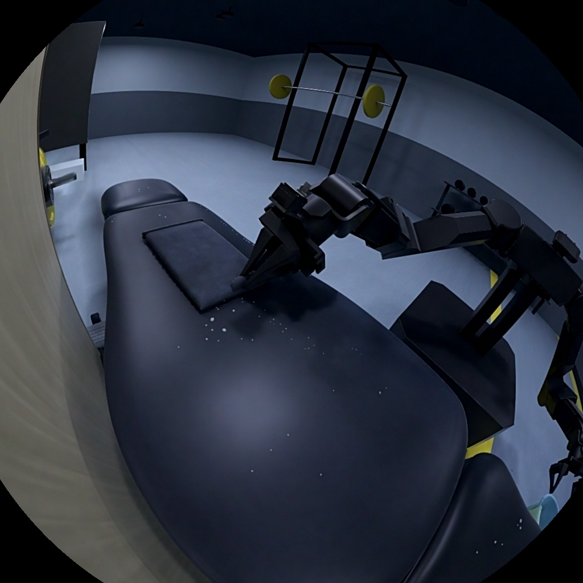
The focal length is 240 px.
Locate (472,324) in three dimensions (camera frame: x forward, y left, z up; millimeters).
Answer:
(710, -675, -122)

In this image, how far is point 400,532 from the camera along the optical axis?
0.403 ft

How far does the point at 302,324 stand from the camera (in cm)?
30.4

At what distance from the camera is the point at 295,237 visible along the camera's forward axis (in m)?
0.313

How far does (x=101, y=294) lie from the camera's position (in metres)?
0.742

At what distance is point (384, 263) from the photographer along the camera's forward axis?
5.169ft

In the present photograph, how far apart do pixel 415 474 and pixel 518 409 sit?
142.9 centimetres

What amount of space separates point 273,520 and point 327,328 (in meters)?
0.233

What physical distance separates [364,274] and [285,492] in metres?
1.338

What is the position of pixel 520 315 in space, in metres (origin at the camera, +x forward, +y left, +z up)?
(0.560, -0.797, -0.084)

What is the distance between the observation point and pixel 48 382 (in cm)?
13.3

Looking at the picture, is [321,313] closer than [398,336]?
Yes

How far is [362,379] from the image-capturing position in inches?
10.22

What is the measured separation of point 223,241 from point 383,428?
0.345 metres

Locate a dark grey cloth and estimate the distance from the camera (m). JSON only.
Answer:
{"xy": [190, 251], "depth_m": 0.327}

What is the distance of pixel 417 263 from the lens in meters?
1.785

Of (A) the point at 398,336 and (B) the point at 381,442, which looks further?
(A) the point at 398,336

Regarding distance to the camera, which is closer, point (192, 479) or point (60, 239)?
point (192, 479)
